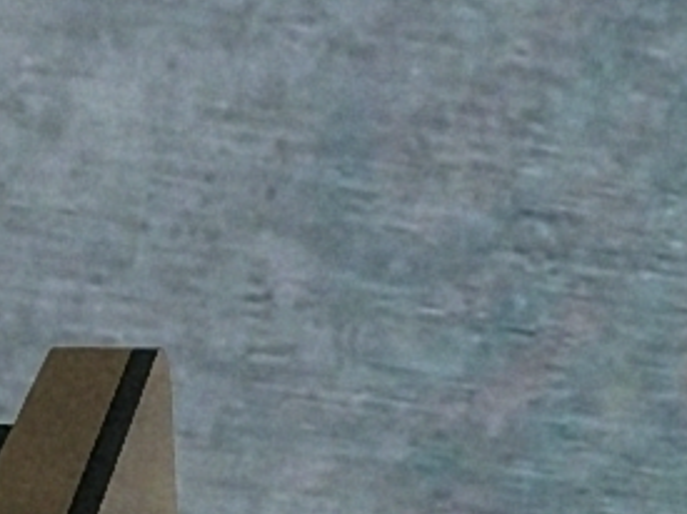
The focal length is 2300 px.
- farther target (the surface at 156,450, the surface at 368,130): surface at 368,130
- the surface at 618,298 depth from viewpoint (centimeters): 39.0
- the surface at 513,61 camera depth (centimeters): 37.5
- the surface at 33,23 → the surface at 368,130 length (centimeters): 5.7
- distance from camera to the surface at 548,353 (centimeters): 39.4
- range to the surface at 96,23 (centimeters): 37.5
- the surface at 33,23 distance from viewpoint (centimeters): 37.5
